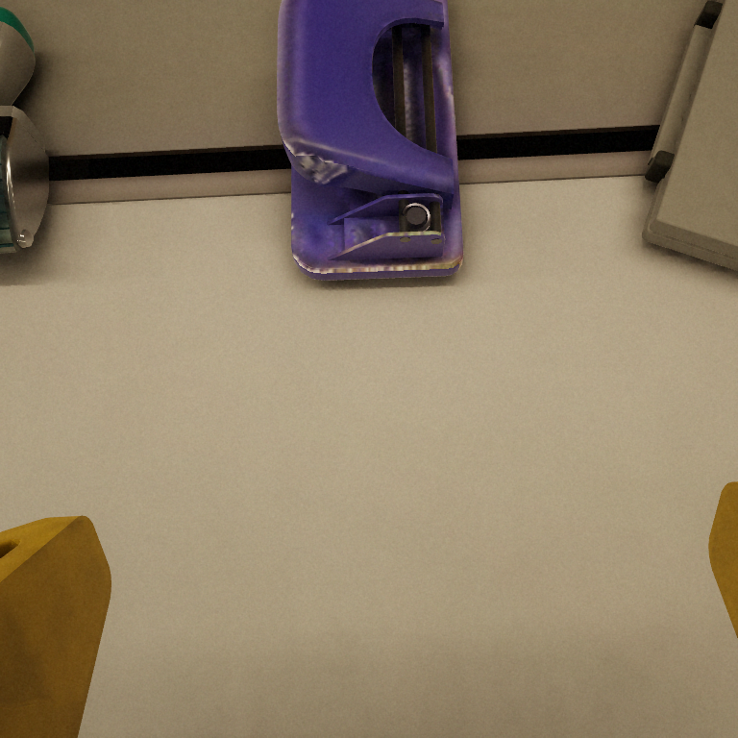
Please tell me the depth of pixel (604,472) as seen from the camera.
7.7 inches
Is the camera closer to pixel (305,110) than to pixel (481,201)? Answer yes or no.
yes
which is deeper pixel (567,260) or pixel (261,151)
pixel (261,151)
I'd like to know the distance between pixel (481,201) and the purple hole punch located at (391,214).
1.3 inches
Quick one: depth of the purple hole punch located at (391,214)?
7.9 inches
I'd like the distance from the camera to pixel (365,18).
7.7 inches
